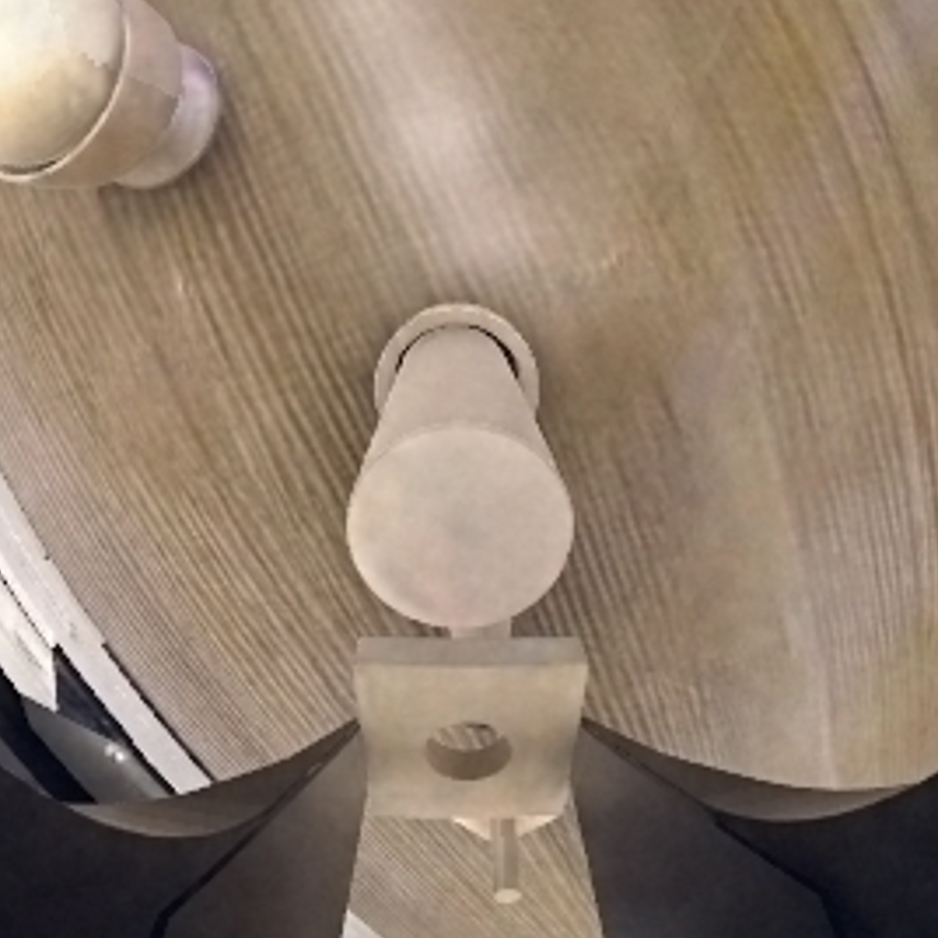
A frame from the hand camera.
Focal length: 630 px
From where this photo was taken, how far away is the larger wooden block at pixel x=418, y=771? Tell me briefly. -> Measured from the camera, the larger wooden block at pixel x=418, y=771 is 113 millimeters away.
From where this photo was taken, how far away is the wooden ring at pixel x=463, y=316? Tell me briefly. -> Measured from the camera, the wooden ring at pixel x=463, y=316 is 144 millimeters away.
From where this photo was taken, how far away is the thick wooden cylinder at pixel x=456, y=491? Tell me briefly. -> Measured from the camera, the thick wooden cylinder at pixel x=456, y=491 is 75 millimeters away.
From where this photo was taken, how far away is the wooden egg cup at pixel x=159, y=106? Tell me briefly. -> Measured from the camera, the wooden egg cup at pixel x=159, y=106 is 108 millimeters away.
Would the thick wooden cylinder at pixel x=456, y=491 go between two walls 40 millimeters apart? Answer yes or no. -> yes
